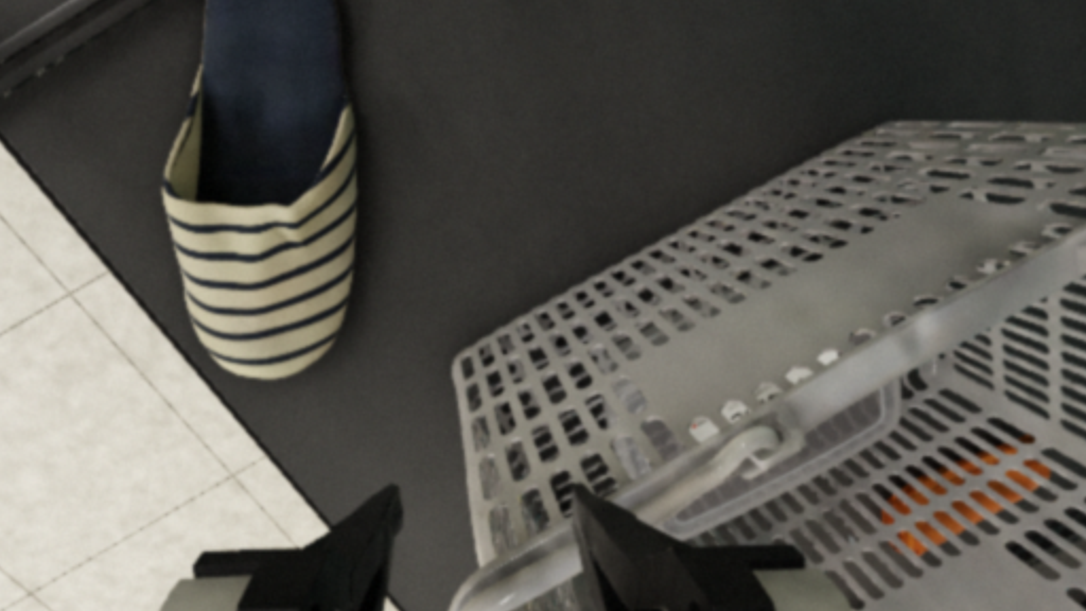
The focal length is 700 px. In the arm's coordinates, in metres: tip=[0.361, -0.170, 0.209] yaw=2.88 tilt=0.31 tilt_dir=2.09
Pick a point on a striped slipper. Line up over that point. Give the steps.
Striped slipper: pixel (283, 306)
Going straight down, the gripper lands at: (378, 234)
Error right in the image ≈ -0.064 m
Error up in the image ≈ -0.028 m
Image right, in the arm's axes = (cos(yaw), sin(yaw)) = (cos(2.88), sin(2.88)) = (-0.966, 0.259)
Image up, in the arm's axes = (-sin(yaw), cos(yaw)) = (-0.259, -0.966)
Move = error right × image right + error up × image up = -0.064 × (-0.966, 0.259) + (-0.028) × (-0.259, -0.966) = (0.069, 0.010) m
Goal = tip + move = (0.361, -0.170) + (0.069, 0.010) = (0.430, -0.160) m
Length of the move = √(0.069² + 0.010²) = 0.070 m
Lined up before the move (within 0.02 m)? 0.070 ≥ 0.02, so no
